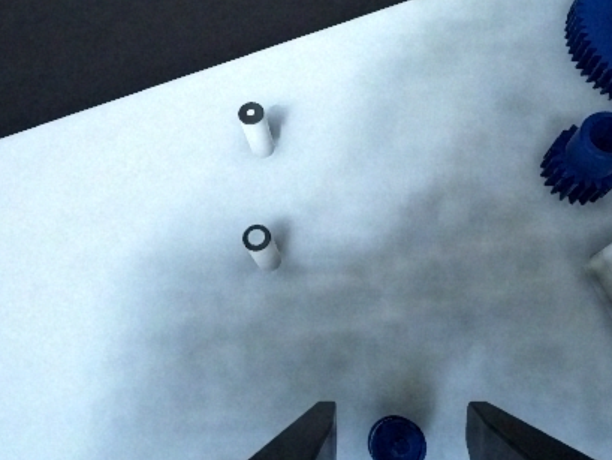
Q: Which of the spot at pixel <32, 162> or the spot at pixel <513, 222> is nearest the gripper's fingertips?
A: The spot at pixel <513, 222> is the closer one.
